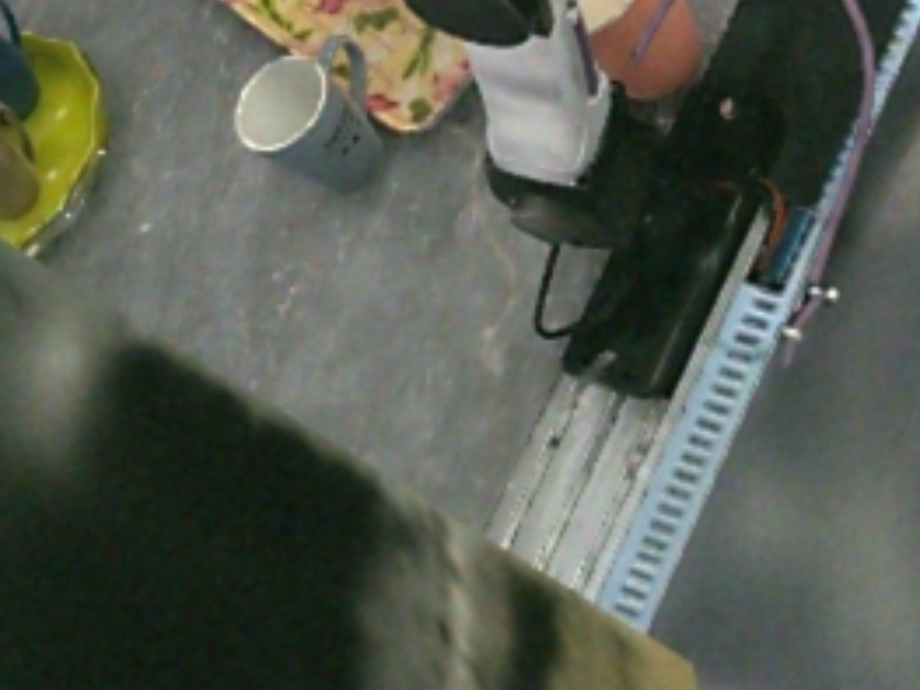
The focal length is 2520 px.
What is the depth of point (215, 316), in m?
1.670
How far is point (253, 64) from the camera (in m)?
1.761
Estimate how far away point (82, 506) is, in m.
0.656
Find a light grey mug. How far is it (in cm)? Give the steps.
Position in the image: (309, 145)
Opposite edges: (292, 56), (319, 188)
Size in the image = √((319 - 292)² + (188 - 56)²) = 135 px
Physical size ≈ 8.7 cm
Depth = focal length · physical size / size in the image = 2520 · 8.7 / 135 = 162.4 cm
